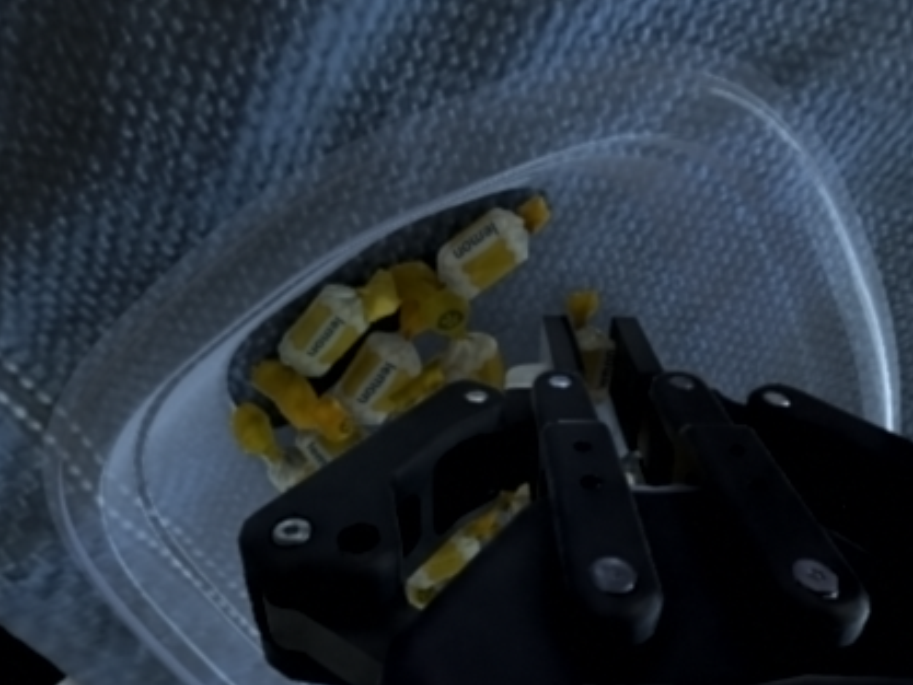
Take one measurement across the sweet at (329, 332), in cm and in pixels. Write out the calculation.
True size ~ 3.9 cm
Endpoints: (278, 408), (362, 286)
Size in the image = sqrt((362 - 278)**2 + (408 - 286)**2) = 148 px
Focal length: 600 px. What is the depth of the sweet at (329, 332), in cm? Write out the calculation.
Depth = focal length * true size / size in the image = 600 * 3.9 / 148 = 15.8 cm
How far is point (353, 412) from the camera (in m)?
0.162
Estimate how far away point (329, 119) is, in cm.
14.2
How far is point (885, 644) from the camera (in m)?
0.075
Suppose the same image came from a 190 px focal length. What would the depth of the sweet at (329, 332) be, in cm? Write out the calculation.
Depth = focal length * true size / size in the image = 190 * 3.9 / 148 = 5.0 cm
